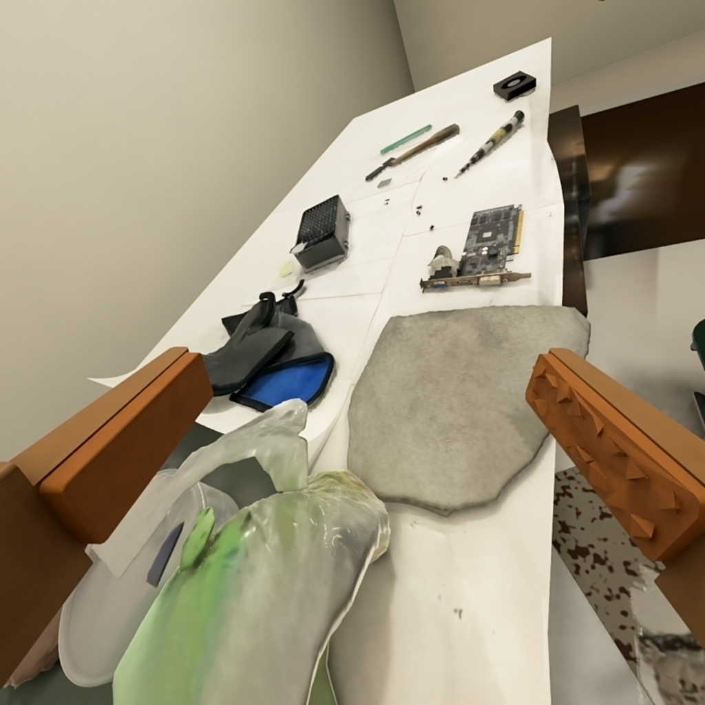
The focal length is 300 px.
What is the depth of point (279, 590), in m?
0.17
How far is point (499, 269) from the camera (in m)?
0.35
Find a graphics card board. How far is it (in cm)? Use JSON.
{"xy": [480, 253], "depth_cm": 39.6}
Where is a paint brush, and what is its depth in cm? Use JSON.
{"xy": [449, 129], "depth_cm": 64.1}
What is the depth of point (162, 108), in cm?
83.1
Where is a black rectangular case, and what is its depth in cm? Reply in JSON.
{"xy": [329, 216], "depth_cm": 56.9}
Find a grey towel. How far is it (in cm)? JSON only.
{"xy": [473, 365], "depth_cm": 28.6}
